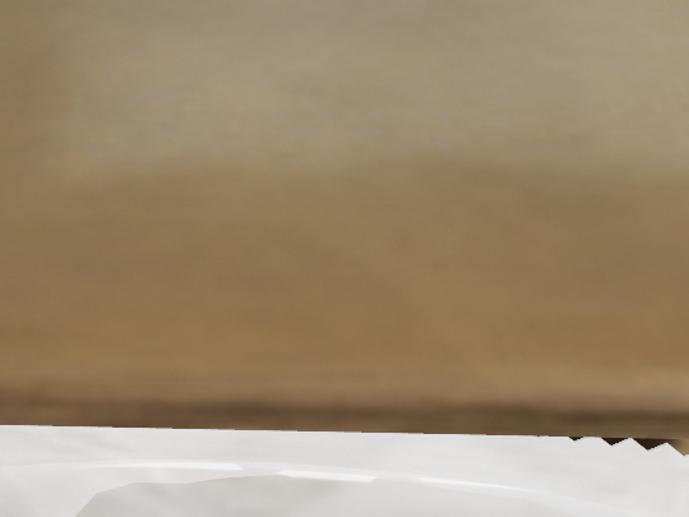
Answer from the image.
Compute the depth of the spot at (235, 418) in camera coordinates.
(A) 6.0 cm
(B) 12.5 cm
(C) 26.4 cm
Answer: A
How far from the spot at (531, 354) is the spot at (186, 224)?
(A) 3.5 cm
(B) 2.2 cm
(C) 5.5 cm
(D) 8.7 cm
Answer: B
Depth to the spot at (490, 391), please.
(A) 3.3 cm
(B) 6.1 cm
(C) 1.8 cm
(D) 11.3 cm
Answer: B
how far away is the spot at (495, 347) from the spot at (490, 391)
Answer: 0.3 cm
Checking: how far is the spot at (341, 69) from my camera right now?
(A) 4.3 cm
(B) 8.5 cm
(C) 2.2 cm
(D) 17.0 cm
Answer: B
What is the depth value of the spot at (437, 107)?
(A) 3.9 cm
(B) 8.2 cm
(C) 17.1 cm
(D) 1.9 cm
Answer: B
